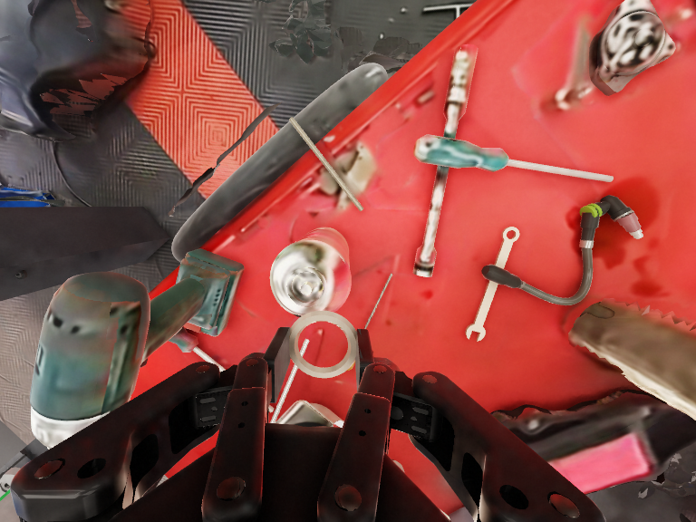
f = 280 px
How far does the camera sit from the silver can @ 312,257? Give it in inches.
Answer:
~8.2 in.
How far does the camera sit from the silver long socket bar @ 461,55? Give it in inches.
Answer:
~12.0 in.
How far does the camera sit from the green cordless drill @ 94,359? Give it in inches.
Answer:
~6.4 in.
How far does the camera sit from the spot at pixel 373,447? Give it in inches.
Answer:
~2.9 in.
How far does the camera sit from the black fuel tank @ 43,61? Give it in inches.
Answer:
~24.7 in.
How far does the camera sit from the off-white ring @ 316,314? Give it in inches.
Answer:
~6.1 in.
